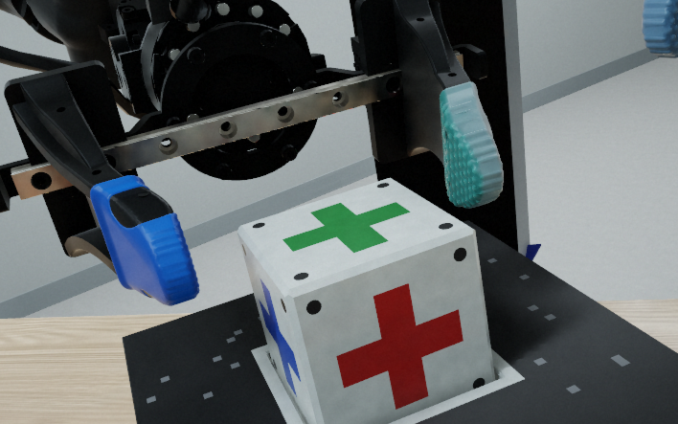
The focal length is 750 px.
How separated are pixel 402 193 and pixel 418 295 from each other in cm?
3.7

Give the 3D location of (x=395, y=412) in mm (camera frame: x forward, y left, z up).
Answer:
(183, -14, -49)

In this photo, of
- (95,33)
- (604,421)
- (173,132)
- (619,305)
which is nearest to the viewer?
(604,421)

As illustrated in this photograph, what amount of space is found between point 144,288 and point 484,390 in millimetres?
88

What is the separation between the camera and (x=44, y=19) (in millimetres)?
389

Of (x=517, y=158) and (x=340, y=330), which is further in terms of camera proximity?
(x=517, y=158)

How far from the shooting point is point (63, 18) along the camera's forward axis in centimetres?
37.2

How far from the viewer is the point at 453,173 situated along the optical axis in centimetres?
20.5

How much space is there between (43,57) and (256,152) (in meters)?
0.09

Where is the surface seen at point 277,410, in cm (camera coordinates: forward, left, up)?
(19.5, 1.6, -5.2)

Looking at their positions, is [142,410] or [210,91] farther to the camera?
[210,91]

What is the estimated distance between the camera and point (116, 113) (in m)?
0.23

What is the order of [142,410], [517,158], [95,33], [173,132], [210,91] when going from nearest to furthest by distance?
[142,410] < [173,132] < [210,91] < [95,33] < [517,158]

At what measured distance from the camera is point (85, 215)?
0.25 m

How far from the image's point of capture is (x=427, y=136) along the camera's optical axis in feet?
0.82

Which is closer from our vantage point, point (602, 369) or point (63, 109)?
point (602, 369)

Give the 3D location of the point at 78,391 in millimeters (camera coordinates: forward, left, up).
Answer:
(451, 156, -108)

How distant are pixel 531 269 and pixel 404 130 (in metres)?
0.07

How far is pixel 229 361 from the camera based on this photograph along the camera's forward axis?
0.22 metres

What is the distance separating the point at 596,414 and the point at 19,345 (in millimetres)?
451

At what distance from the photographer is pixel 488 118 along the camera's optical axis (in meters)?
0.47

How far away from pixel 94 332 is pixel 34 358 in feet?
0.13

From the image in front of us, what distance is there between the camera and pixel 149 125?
0.830 ft
